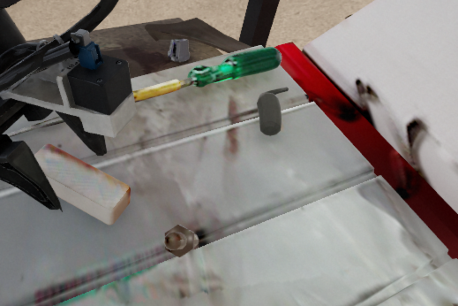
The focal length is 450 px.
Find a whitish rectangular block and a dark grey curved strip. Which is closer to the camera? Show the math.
Whitish rectangular block: at (68, 181), depth ≈ 39.7 cm
Dark grey curved strip: at (199, 30), depth ≈ 67.9 cm
Compare the depths: 39.7 < 67.9
Answer: whitish rectangular block
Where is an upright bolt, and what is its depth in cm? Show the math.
Position in the image: (181, 236)
Endpoints: (165, 232), (193, 248)
Size in the image = √((193 - 165)² + (248 - 232)²) = 32 px
True size ≈ 2.5 cm
Distance = focal length × true size / size in the image = 450 × 2.5 / 32 = 35.2 cm
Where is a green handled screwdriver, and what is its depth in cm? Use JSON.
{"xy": [243, 62], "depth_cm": 52.8}
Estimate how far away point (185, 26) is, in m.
0.683
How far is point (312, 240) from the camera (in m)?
0.419
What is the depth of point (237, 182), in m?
0.452
